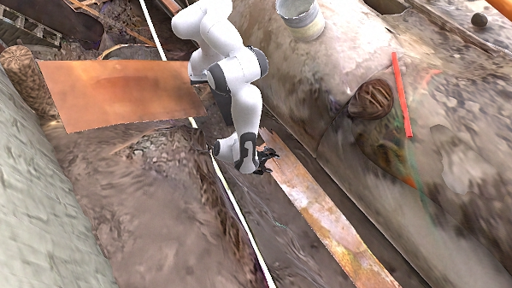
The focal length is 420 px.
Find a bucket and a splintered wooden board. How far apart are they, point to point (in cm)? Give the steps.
Bucket: pixel (296, 12), depth ≈ 200.6 cm
Splintered wooden board: pixel (310, 191), depth ≈ 191.4 cm
Gap in the image plane ≈ 84.4 cm
Depth gap = 200.6 - 191.4 = 9.2 cm
Distance = √(gap in the image plane² + depth gap²) = √(84.4² + 9.2²) = 84.9 cm
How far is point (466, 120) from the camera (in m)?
1.57
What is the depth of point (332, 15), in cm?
197.9
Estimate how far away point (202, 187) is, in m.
1.61
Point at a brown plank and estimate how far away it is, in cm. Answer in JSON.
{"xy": [102, 102], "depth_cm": 164.0}
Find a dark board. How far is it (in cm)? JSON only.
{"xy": [43, 12], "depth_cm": 231.0}
